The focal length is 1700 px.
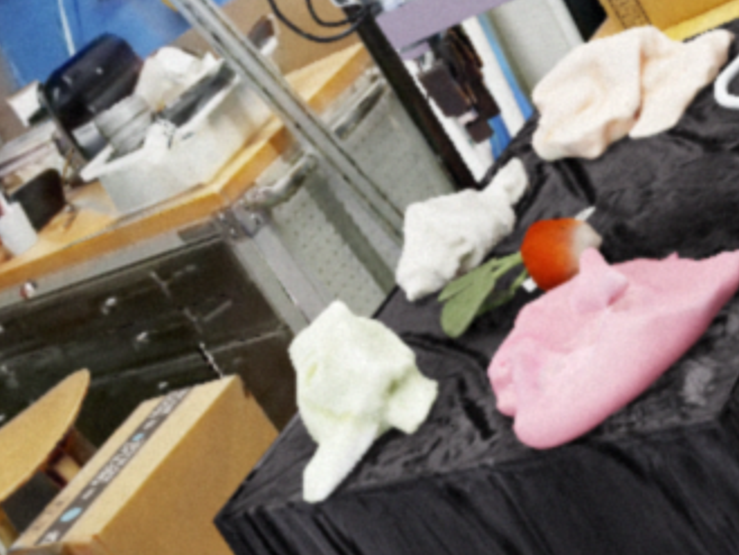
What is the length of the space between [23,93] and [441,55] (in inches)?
74.47

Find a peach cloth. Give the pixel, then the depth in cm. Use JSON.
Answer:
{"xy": [596, 102], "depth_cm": 208.5}

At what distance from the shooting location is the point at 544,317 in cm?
164.2

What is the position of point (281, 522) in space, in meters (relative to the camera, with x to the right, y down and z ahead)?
(-0.088, 0.248, 1.717)

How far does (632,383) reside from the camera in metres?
1.467

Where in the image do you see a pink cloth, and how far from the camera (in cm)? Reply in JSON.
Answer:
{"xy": [580, 351], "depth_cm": 151.9}

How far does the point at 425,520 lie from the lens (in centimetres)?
161.5

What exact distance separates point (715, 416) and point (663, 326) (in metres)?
0.125

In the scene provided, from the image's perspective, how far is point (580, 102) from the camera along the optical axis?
2085 millimetres

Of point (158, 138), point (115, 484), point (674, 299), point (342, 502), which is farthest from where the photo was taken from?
point (158, 138)

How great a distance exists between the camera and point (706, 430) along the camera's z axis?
54.75 inches

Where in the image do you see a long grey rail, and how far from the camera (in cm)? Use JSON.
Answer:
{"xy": [279, 99], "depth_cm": 272.4}

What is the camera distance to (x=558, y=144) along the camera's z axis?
207.6cm

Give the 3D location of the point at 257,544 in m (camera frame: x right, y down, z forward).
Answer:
(-0.116, 0.277, 1.756)

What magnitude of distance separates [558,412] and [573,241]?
310mm

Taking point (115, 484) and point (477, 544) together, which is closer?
point (477, 544)

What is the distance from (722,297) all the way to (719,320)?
0.022 metres

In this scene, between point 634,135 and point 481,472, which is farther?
point 634,135

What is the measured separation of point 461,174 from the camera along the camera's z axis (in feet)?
6.983

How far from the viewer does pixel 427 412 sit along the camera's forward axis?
1.677 m
